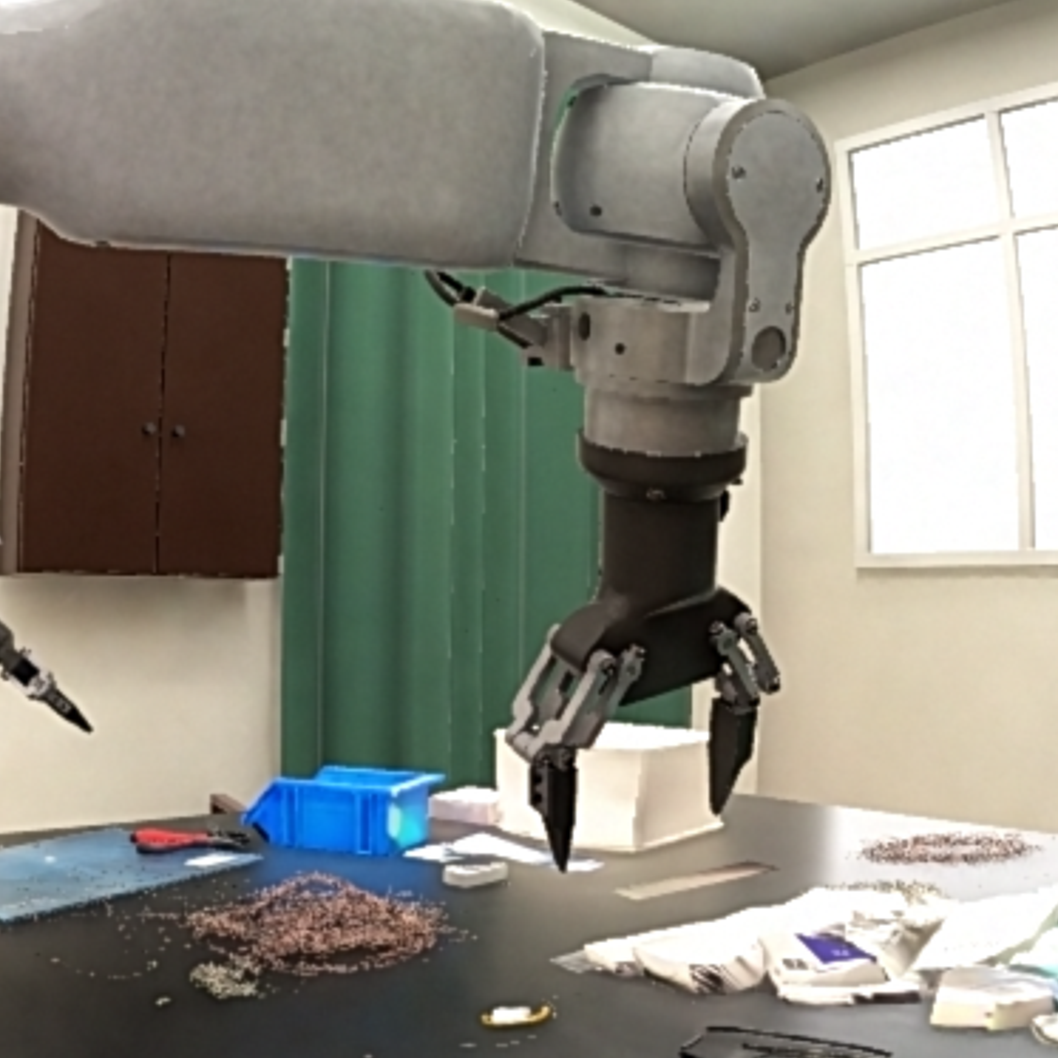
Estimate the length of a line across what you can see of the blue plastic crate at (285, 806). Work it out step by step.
Physical span ~ 19.6 cm
Edges: (252, 804), (428, 817)
Apparent span = sqrt((428 - 252)**2 + (817 - 804)**2) = 176 px
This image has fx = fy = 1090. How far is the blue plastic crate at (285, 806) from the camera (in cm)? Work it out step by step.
Depth = focal length * physical span / apparent span = 1090 * 19.6 / 176 = 121.4 cm
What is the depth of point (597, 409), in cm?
40.4
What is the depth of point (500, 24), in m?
0.310
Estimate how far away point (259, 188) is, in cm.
30.7
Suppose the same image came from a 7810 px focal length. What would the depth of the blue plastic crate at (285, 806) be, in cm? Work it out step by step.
Depth = focal length * physical span / apparent span = 7810 * 19.6 / 176 = 869.8 cm
